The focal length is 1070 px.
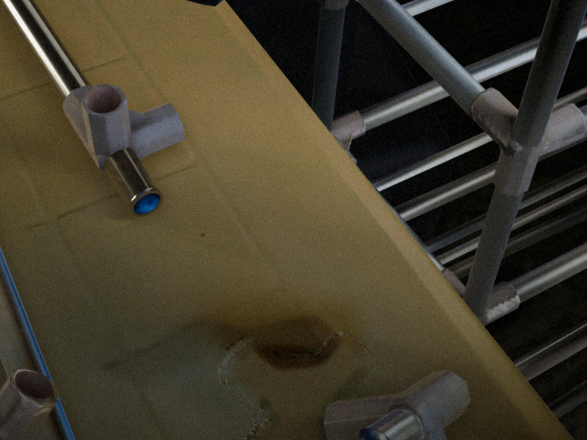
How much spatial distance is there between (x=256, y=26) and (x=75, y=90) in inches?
19.72

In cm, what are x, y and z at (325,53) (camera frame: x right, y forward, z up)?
(2.8, 93.3, 14.5)

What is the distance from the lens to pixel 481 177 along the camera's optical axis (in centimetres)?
129.5

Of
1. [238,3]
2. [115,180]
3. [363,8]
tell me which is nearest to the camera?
[115,180]

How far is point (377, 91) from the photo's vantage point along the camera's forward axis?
56.86 inches

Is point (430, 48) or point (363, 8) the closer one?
point (430, 48)

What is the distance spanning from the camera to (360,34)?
151.1 cm

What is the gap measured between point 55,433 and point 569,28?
14.54 inches

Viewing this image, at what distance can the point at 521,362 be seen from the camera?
3.766ft

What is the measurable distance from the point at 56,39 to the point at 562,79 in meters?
0.332

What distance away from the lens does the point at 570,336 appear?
116.8 cm

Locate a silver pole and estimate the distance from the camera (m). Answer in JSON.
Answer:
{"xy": [19, 4], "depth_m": 0.735}

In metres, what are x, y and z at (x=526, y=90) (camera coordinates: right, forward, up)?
(0.150, 0.689, 0.083)

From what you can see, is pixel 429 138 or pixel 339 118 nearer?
pixel 339 118

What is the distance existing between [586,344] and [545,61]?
58.6 centimetres

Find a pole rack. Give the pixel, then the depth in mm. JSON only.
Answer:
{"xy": [508, 126], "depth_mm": 733}

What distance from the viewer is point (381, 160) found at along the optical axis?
4.525 feet

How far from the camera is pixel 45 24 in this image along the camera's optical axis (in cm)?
72.5

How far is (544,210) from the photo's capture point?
1275mm
